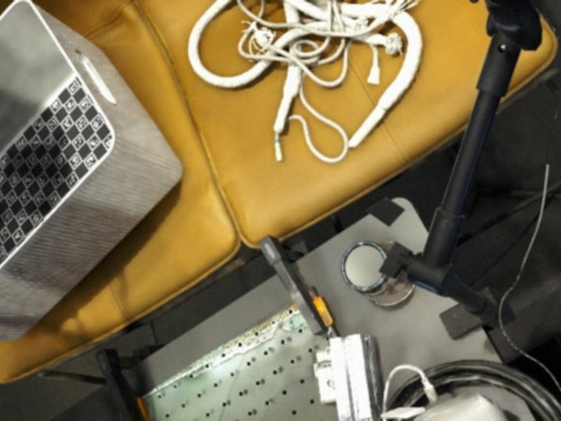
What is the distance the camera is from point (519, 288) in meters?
1.578

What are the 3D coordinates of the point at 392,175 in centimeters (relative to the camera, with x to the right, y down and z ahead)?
(13.9, -4.3, 99.9)

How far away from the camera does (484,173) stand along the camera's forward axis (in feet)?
5.406

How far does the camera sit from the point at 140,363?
1.026 metres

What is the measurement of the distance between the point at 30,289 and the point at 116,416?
0.201 meters

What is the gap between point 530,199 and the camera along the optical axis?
4.302ft

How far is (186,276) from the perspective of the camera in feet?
3.571

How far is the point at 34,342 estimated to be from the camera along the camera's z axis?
1169mm

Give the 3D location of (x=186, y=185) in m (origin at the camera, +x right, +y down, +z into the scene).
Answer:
(-0.125, -0.033, 1.084)

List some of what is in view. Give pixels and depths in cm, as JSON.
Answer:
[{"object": "thick white rope", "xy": [389, 97], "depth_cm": 98.6}, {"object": "white plastic storage box", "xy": [147, 171], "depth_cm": 102.0}, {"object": "white rounded box", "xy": [446, 411], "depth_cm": 75.1}, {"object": "thin white rope", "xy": [392, 10], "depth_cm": 99.2}]

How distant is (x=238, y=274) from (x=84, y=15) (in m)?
0.833

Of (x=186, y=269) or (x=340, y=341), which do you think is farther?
(x=186, y=269)

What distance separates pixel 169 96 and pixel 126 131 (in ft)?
0.512

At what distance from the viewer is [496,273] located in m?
1.603

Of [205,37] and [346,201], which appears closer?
[346,201]

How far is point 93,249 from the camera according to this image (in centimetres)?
108.4

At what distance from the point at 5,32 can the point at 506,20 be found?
0.760 m

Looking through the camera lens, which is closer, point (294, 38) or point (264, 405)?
point (264, 405)
